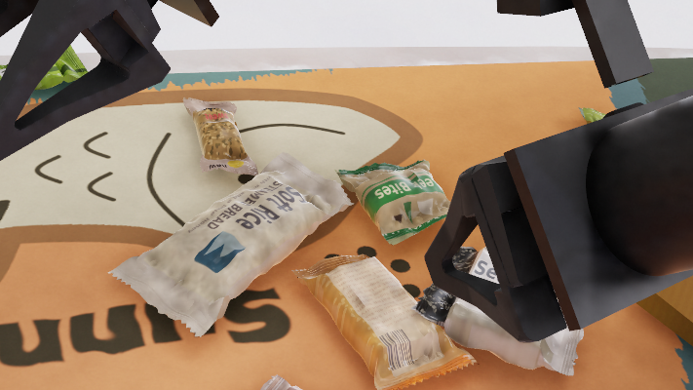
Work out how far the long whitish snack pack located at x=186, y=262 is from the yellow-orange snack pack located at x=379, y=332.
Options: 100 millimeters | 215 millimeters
100 millimeters
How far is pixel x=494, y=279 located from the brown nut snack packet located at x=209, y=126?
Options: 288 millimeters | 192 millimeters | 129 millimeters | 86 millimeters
192 millimeters
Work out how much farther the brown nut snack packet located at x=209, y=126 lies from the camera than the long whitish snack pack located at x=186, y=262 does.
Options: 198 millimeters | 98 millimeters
98 millimeters
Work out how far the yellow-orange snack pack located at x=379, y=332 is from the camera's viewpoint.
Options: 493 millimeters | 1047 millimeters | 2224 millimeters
493 millimeters
